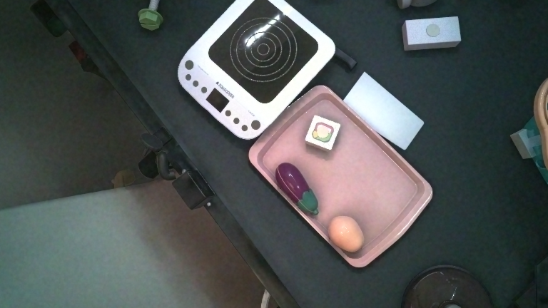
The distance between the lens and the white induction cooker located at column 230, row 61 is 574 mm.
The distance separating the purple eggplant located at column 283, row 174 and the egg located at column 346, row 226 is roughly 103 mm.
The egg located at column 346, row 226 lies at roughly 529 mm from the camera.
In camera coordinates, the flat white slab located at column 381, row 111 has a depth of 584 mm.
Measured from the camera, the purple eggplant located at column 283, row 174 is 550 mm away.
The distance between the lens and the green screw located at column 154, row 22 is 599 mm.
